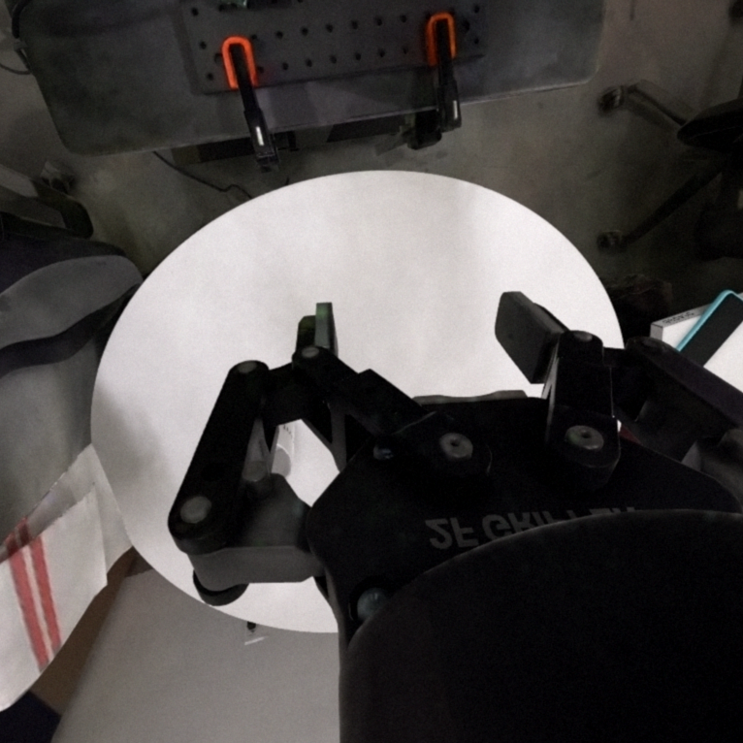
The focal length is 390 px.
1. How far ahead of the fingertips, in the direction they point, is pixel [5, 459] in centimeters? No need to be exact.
14cm
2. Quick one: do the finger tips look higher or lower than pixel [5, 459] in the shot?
higher
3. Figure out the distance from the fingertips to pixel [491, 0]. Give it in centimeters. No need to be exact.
45cm
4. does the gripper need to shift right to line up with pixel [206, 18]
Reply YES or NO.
NO
